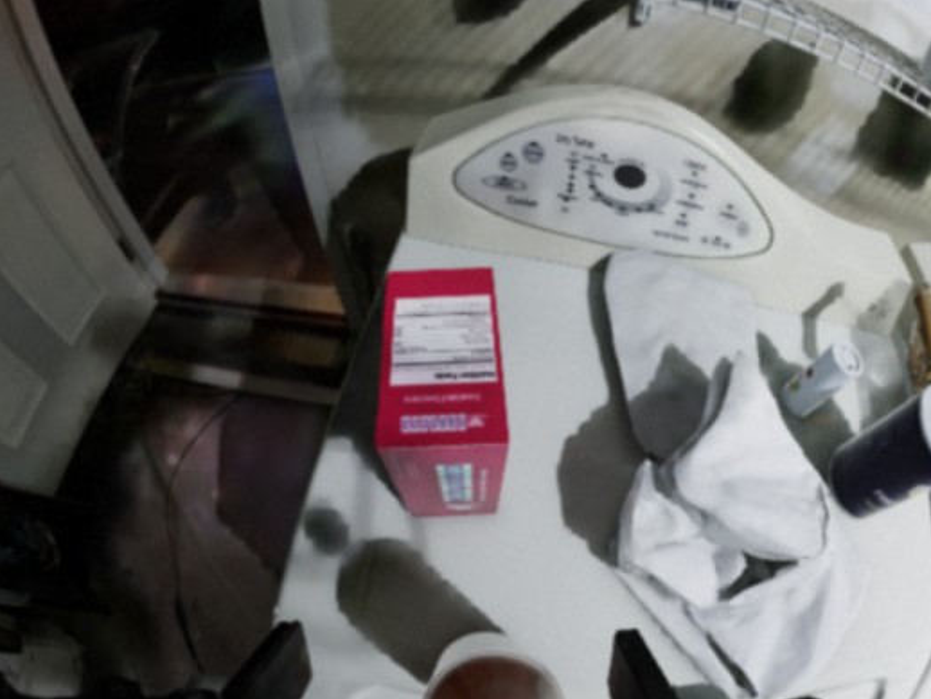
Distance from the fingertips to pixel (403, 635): 21.4 cm.
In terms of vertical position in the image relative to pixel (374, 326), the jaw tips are further down.
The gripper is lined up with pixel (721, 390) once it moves 19.1 cm right and 5.5 cm up.
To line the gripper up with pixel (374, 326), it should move 9.7 cm left and 11.1 cm up.
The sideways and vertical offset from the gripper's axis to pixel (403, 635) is 5.2 cm left and 12.2 cm down.
